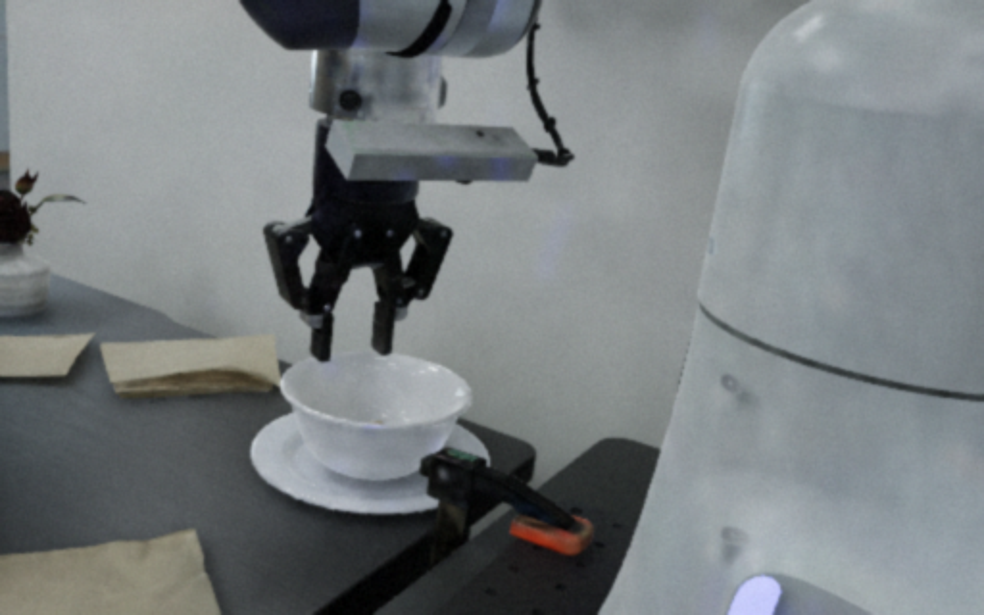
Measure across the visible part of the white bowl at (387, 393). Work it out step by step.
Actual size ≈ 12.1 cm
Edge pixels: (294, 416), (459, 416)
Apparent size = 459 - 294 = 165 px
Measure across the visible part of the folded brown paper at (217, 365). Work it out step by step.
Actual size ≈ 14.9 cm
Edge pixels: (107, 371), (278, 362)
Apparent size = √((278 - 107)² + (371 - 362)²) = 171 px
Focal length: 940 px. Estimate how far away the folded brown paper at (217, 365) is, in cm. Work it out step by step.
Distance = focal length × actual size / apparent size = 940 × 14.9 / 171 = 81.9 cm
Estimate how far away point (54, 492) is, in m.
0.65
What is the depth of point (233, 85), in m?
1.05
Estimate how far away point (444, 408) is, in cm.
75.1
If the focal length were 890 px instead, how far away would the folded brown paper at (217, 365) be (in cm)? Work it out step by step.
Distance = focal length × actual size / apparent size = 890 × 14.9 / 171 = 77.5 cm
